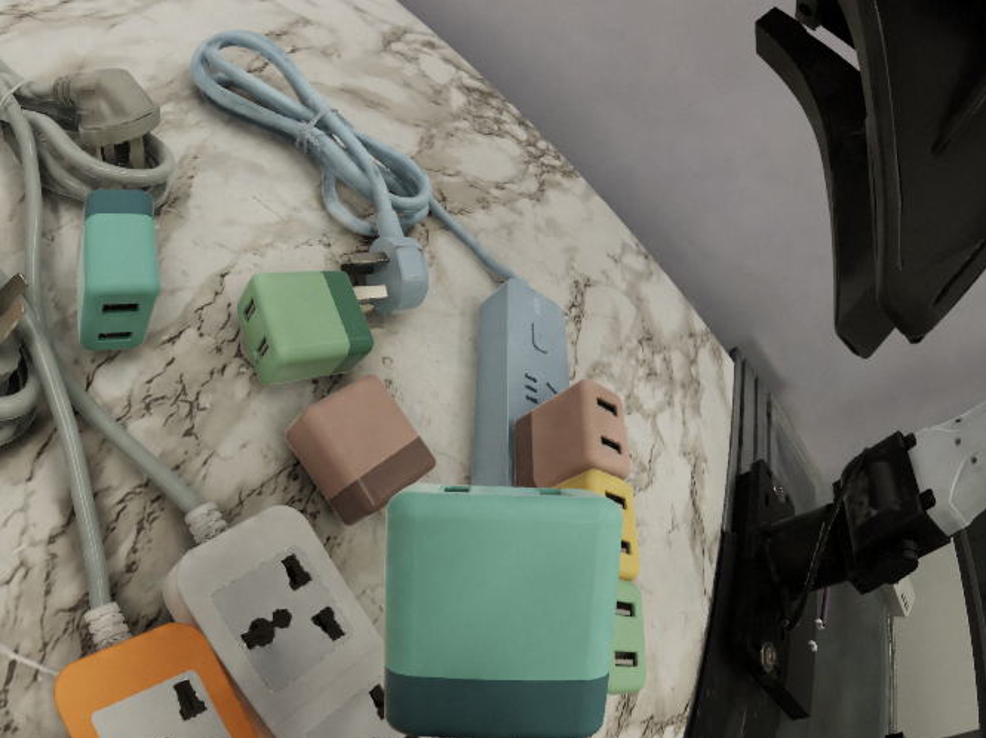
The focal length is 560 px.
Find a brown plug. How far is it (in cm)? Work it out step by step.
Location: (378, 461)
Endpoints: (314, 483), (407, 418)
Apparent size = √((407 - 314)² + (483 - 418)²) = 113 px
True size ≈ 4.4 cm
Distance from the camera = focal length · true size / apparent size = 560 · 4.4 / 113 = 21.8 cm
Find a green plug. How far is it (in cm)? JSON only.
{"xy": [307, 341], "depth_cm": 20.5}
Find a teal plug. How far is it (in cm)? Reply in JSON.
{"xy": [460, 575], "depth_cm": 9.0}
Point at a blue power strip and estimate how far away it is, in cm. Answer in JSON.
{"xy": [512, 317], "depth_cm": 29.0}
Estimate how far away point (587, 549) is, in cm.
9.0
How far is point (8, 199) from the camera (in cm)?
16.3
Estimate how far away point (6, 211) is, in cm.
16.2
